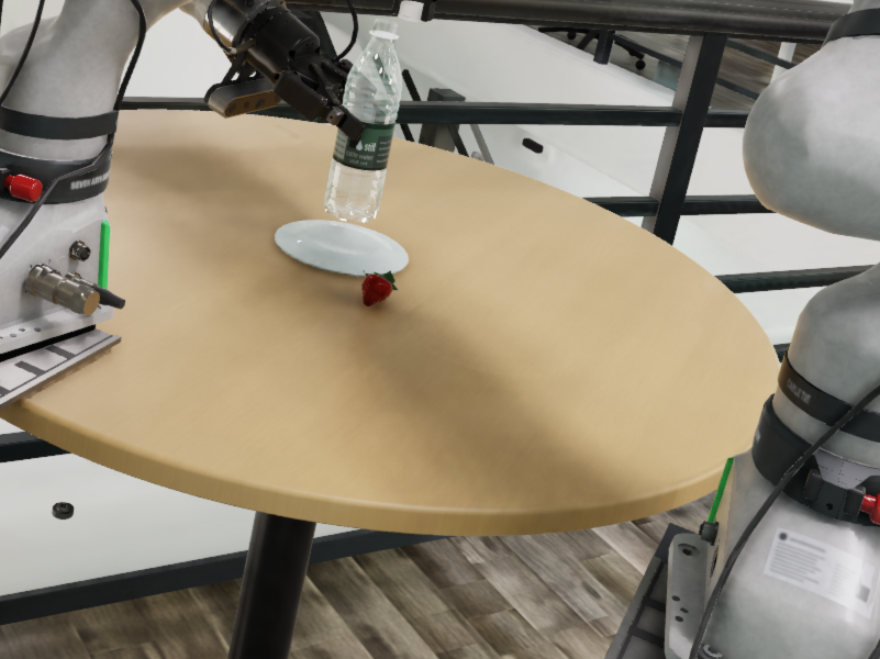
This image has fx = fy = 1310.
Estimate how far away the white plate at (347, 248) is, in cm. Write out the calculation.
Actual size ≈ 15.6 cm
Opposite edges: (274, 234), (408, 261)
Size in pixels = sqrt((408 - 274)^2 + (261 - 234)^2) = 137 px
Distance from the camera = focal length * actual size / size in pixels = 1310 * 15.6 / 137 = 149.2 cm
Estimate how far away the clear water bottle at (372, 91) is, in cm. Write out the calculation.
Actual size ≈ 22.7 cm
Opposite edges: (349, 220), (386, 19)
Size in pixels = sqrt((386 - 349)^2 + (220 - 19)^2) = 204 px
Distance from the camera = focal length * actual size / size in pixels = 1310 * 22.7 / 204 = 145.8 cm
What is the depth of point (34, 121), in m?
1.085
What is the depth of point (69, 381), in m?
1.098
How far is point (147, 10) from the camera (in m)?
1.076
